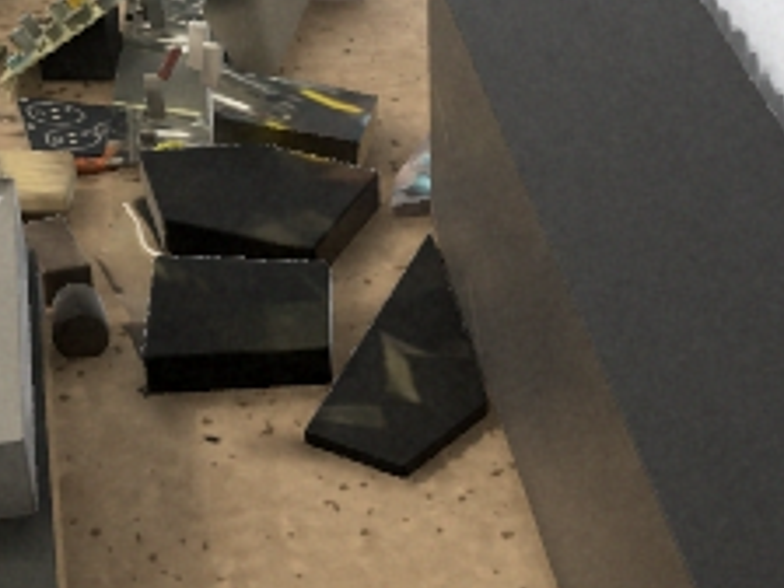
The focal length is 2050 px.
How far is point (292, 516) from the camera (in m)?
0.89
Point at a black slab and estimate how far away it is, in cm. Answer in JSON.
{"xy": [435, 397], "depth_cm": 93.8}
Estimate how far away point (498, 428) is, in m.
0.94
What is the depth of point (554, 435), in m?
0.81
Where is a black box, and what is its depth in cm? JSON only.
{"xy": [201, 295], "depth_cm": 97.6}
